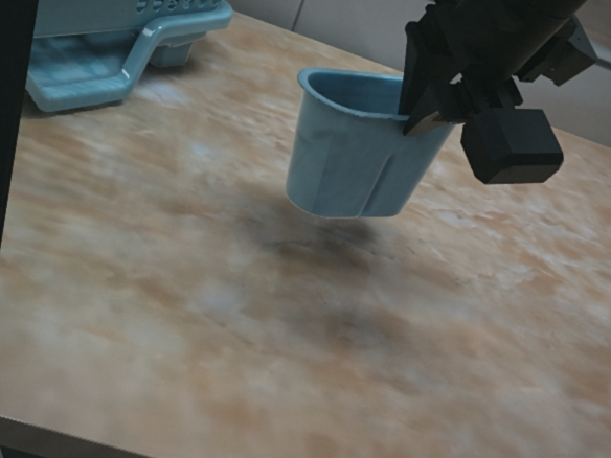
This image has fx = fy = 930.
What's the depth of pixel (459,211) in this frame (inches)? Around 34.0 inches
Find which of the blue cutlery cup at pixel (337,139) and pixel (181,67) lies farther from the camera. Pixel (181,67)
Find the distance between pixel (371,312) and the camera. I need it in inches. Around 26.6 inches
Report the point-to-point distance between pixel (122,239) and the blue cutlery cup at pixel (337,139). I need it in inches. Around 6.5 inches
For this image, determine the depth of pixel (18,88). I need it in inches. Around 9.4 inches
